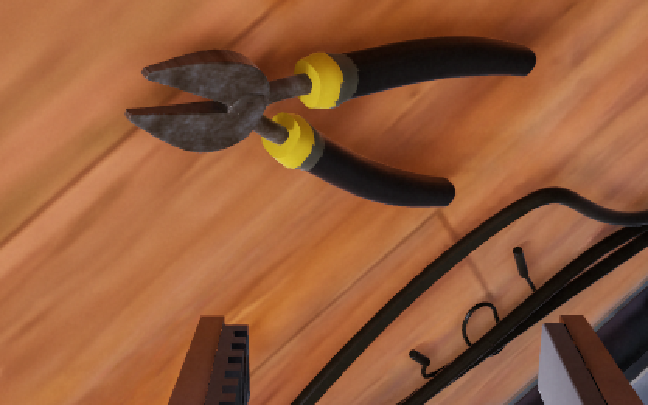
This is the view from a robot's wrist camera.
(1) whats closer to the camera the spot at pixel (370, 188) or the black handled pliers at pixel (218, 129)
Answer in JSON.
Solution: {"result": "black handled pliers at pixel (218, 129)"}
(2) which one closer to camera, the spot at pixel (571, 402) or the spot at pixel (191, 112)? Answer in JSON.
Solution: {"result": "spot at pixel (571, 402)"}
(3) What's the camera's distance to the spot at pixel (555, 275)? Measure in inches. A rough figure will do. Answer in JSON.
Solution: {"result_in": 27}
(4) Figure out whether the spot at pixel (555, 354) or the spot at pixel (212, 89) is nearer the camera. Answer in JSON.
Solution: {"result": "spot at pixel (555, 354)"}
(5) Looking at this photo, what's the depth of the spot at pixel (411, 69)? Measure in inches. A rough figure will do. Answer in JSON.
Solution: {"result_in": 16}
